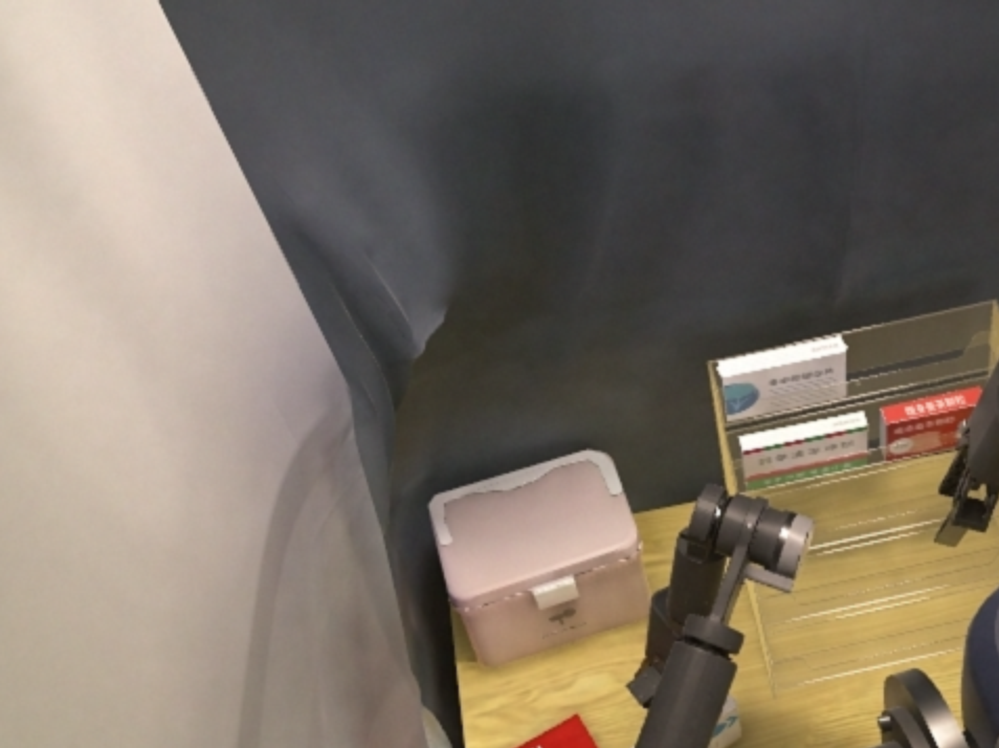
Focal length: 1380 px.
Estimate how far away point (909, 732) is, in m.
0.762
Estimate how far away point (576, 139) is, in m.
1.252
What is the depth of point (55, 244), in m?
0.786
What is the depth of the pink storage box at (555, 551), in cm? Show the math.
Real span ~ 21.9 cm
Opposite edges: (446, 587), (636, 525)
Apparent span = sqrt((636 - 446)**2 + (587 - 525)**2) = 200 px
Distance = focal length * real span / apparent span = 1380 * 21.9 / 200 = 151.1 cm
